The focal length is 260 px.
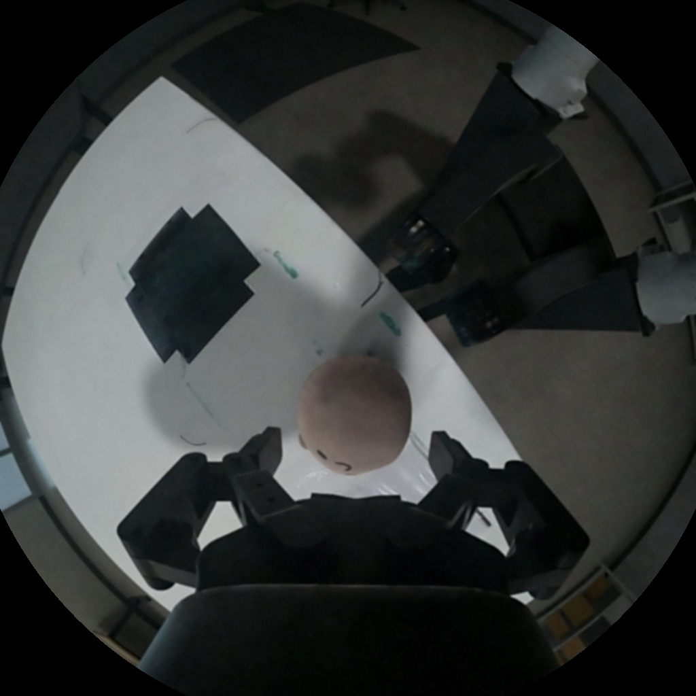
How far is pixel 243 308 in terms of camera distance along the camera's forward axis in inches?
9.30

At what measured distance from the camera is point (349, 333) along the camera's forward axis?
23.6 centimetres

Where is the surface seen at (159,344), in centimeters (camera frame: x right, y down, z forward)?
(-20.8, -0.3, 24.0)

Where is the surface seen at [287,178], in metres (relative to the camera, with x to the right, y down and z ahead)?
(-0.061, -0.173, 0.227)

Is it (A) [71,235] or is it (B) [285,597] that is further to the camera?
(A) [71,235]

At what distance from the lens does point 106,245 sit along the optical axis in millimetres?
233

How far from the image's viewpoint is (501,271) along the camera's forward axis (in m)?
0.950

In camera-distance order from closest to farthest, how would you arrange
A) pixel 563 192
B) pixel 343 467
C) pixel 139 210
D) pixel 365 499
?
pixel 365 499
pixel 343 467
pixel 139 210
pixel 563 192

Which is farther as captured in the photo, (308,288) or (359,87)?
(359,87)

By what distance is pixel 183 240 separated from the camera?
0.232 metres

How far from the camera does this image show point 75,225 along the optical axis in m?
0.231

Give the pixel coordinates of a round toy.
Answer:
(372, 408)

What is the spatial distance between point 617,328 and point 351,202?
0.985 m

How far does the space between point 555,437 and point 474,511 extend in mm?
1403

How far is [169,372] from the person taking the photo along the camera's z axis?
0.793 feet

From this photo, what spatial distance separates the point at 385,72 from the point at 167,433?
179.2 centimetres

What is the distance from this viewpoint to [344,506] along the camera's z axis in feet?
0.242

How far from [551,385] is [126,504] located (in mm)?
1493
